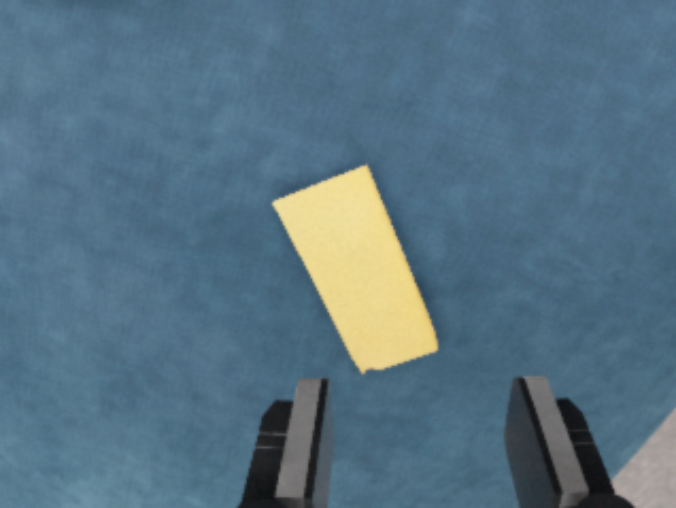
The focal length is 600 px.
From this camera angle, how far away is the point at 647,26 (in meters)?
0.213

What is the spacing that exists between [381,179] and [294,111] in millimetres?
47

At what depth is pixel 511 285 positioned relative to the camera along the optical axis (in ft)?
0.905

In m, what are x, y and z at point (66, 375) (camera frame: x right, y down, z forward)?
(-0.156, 0.067, 0.315)

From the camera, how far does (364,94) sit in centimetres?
23.6

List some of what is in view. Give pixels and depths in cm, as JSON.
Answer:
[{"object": "yellow strip", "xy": [364, 249], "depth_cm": 26.7}]

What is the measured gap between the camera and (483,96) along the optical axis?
0.234 meters

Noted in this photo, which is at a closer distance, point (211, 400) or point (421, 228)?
point (421, 228)

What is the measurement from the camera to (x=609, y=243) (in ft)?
0.861

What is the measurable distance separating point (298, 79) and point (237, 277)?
98 millimetres

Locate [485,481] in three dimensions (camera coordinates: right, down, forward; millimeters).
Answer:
(90, 141, 344)

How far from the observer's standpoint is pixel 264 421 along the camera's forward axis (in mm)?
121

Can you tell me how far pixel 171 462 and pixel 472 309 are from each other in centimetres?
20.7

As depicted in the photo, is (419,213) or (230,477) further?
(230,477)

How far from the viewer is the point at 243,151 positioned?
25.0 cm

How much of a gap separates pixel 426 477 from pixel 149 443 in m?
0.169

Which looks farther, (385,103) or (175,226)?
(175,226)

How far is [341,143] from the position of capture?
24.7cm
